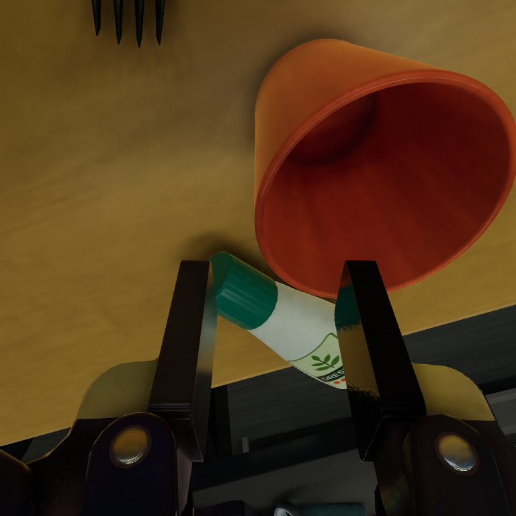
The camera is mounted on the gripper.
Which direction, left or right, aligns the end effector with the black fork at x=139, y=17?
left
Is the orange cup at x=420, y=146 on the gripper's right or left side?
right
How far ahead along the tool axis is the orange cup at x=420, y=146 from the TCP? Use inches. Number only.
2.8
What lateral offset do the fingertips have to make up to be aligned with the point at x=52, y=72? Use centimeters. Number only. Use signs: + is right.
-8.7
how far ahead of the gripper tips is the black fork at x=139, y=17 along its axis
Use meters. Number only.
0.085
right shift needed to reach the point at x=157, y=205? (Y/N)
N.
